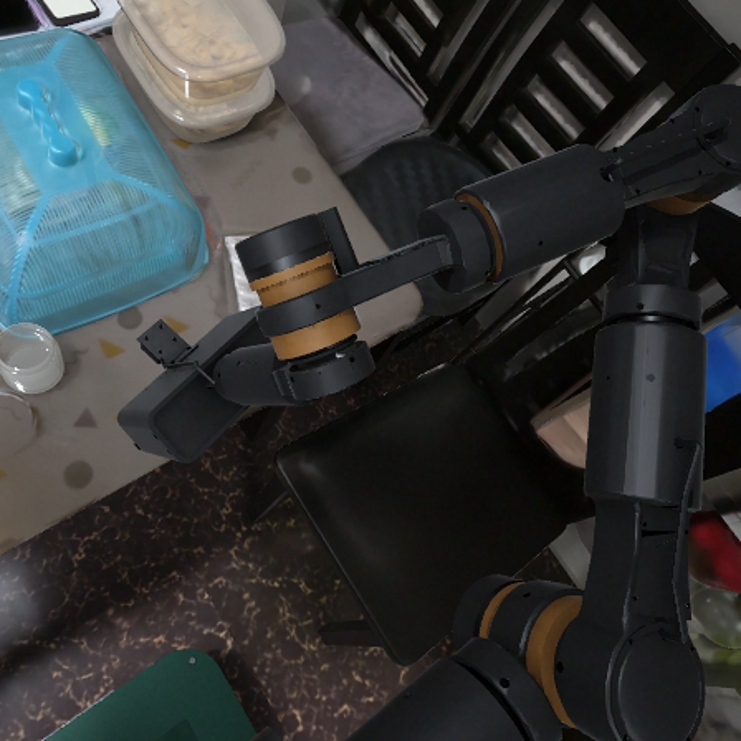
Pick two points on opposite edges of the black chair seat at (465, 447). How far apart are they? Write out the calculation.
True span ~ 38.2 cm
Edges: (422, 374), (532, 560)
Span in the image = sqrt((532 - 422)**2 + (560 - 374)**2) = 216 px
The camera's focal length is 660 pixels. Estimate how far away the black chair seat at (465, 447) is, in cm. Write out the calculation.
Depth = focal length * true span / span in the image = 660 * 38.2 / 216 = 116.7 cm
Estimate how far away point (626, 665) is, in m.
0.395
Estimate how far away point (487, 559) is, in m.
1.142
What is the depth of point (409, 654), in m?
1.047
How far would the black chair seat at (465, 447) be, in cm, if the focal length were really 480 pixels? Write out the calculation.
Depth = focal length * true span / span in the image = 480 * 38.2 / 216 = 84.9 cm
